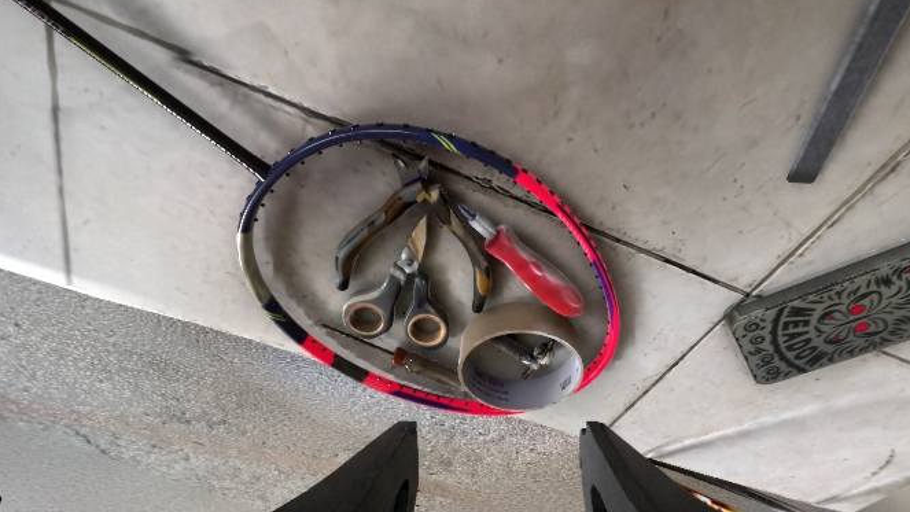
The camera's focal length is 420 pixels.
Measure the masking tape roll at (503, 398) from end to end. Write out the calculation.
Actual size ≈ 7.7 cm
Edge pixels: (459, 356), (581, 356)
Apparent size = 581 − 459 = 122 px
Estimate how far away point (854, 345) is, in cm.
27.5
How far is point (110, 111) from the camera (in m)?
0.209
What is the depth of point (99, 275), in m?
0.264
